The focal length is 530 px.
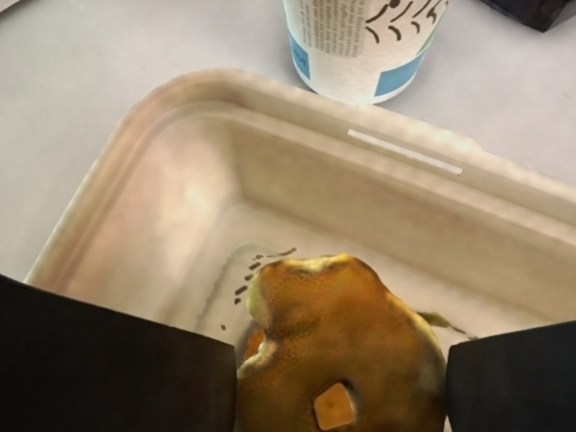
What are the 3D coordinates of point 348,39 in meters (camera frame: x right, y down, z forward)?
(0.022, -0.064, 0.193)

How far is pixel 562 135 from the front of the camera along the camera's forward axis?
226mm

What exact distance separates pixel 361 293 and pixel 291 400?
21 millimetres

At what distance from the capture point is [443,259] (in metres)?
0.17

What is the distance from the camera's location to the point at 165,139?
6.22 inches

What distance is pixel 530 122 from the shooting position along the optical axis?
0.752ft

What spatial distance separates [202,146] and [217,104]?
0.02 metres

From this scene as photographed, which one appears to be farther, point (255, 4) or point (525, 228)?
point (255, 4)

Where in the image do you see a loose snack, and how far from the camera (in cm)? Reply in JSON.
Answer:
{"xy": [337, 300], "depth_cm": 9.3}

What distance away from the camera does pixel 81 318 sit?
1.35 inches

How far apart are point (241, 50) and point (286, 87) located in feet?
0.37

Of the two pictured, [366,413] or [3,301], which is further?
[366,413]

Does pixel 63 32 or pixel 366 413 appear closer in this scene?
pixel 366 413

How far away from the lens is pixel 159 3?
0.26 m

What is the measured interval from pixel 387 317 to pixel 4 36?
24.4 centimetres

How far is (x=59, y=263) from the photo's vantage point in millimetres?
147

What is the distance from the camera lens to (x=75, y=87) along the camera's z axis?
0.793ft

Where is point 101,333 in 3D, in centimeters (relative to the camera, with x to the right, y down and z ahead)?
(-1.3, 0.8, 3.7)
